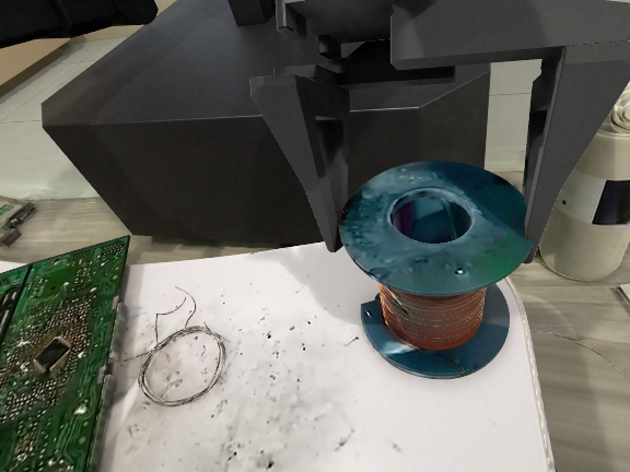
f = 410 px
* **distance from camera to the spot at pixel 111,453:** 21 centimeters
* **greater camera distance (the silver solder wire coil located at 155,351, the spot at pixel 501,424):** The silver solder wire coil located at 155,351
* **distance between the spot at pixel 325,109 and the silver solder wire coil located at 155,351:** 17 centimeters
* **the spot at pixel 94,321 range from camera:** 26 centimeters
* **the spot at pixel 455,394 depth (from camera):** 19 centimeters
* **camera range to the spot at pixel 21,63:** 147 centimeters
